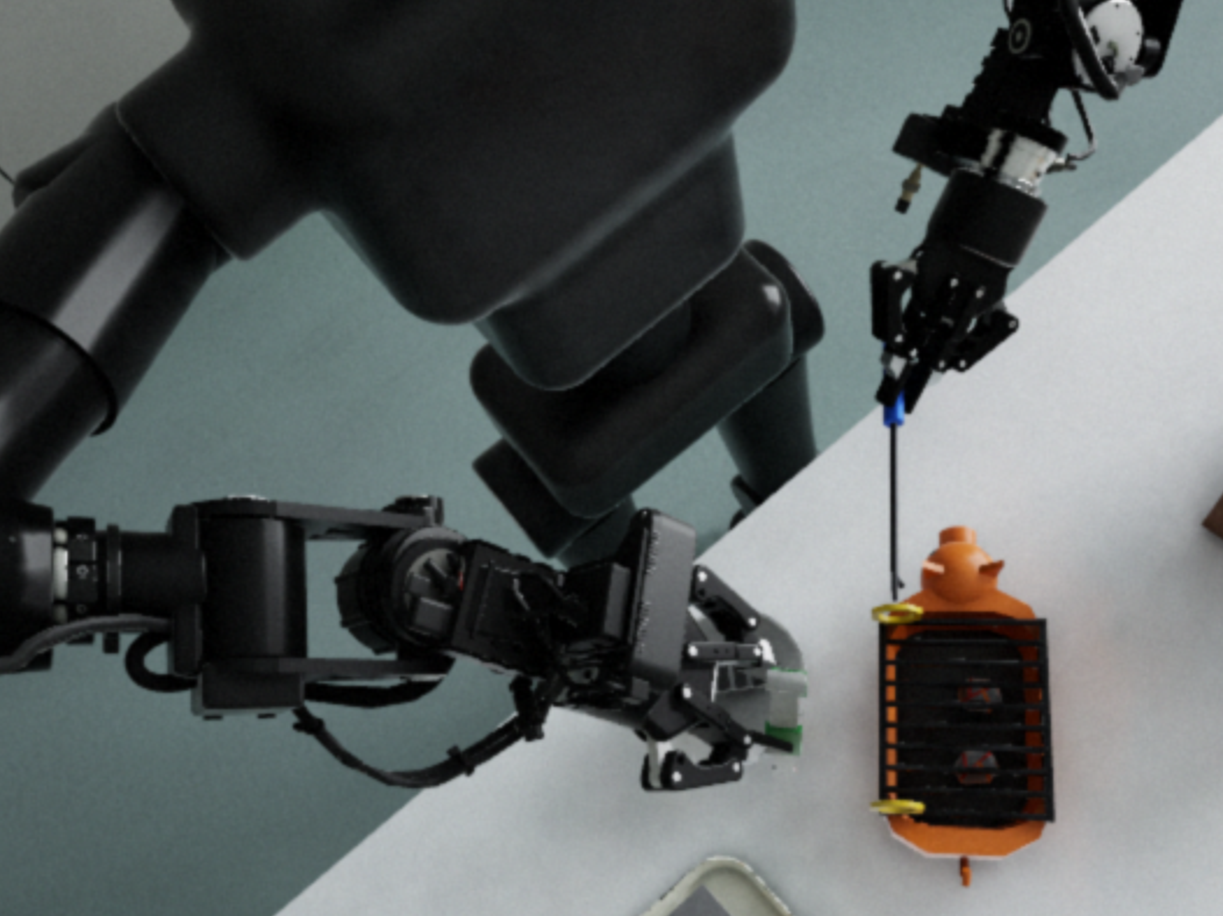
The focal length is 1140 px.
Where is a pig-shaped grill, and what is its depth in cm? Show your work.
Location: (961, 575)
Endpoints: (962, 526), (962, 885)
Apparent size = 885 − 526 = 359 px
Physical size ≈ 27.4 cm
Distance = focal length × physical size / apparent size = 1140 × 27.4 / 359 = 87.0 cm
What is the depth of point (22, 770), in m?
1.94
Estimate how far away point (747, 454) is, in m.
1.26
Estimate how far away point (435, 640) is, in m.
0.56
